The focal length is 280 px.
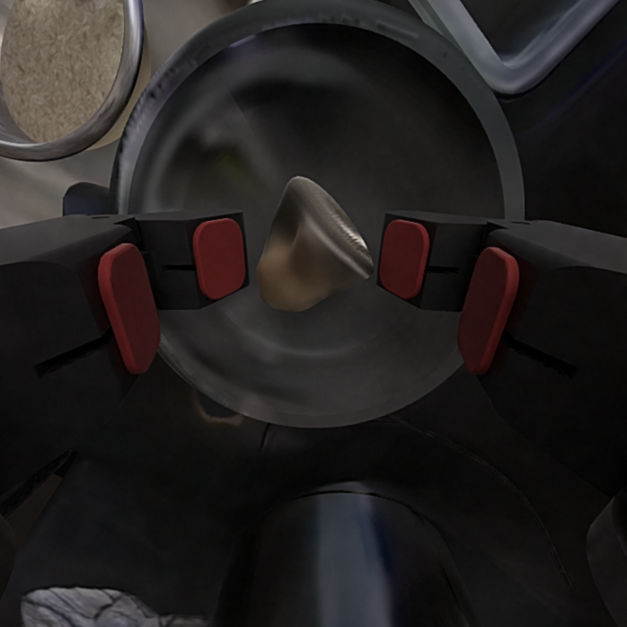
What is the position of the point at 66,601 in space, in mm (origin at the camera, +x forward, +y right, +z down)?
(296, -275, 322)

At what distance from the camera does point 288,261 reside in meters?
0.147

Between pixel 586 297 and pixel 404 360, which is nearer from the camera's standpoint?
pixel 586 297

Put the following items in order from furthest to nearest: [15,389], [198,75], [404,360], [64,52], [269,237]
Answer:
1. [64,52]
2. [404,360]
3. [269,237]
4. [198,75]
5. [15,389]

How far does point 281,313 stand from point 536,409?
0.164 m

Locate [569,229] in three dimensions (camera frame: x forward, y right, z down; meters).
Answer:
(0.094, 0.081, -0.026)

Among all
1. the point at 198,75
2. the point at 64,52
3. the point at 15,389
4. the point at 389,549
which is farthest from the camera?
the point at 64,52

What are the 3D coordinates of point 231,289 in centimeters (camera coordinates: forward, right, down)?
(13.9, -4.1, -1.1)

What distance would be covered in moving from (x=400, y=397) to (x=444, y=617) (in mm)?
157

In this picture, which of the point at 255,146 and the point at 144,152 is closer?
the point at 144,152

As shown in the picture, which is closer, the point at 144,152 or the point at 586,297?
the point at 586,297

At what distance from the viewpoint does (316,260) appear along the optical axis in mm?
135

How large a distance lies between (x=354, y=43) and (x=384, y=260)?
0.290ft

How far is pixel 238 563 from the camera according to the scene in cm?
23.1

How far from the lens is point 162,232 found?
0.112 metres

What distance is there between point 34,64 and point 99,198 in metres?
0.304

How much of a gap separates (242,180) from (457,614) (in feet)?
1.057

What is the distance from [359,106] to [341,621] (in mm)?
301

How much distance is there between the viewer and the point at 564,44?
0.126 meters

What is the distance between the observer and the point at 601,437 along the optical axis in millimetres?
55

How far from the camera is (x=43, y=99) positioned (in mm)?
288

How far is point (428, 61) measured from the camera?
4.51 inches

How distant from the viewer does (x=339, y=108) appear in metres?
0.168
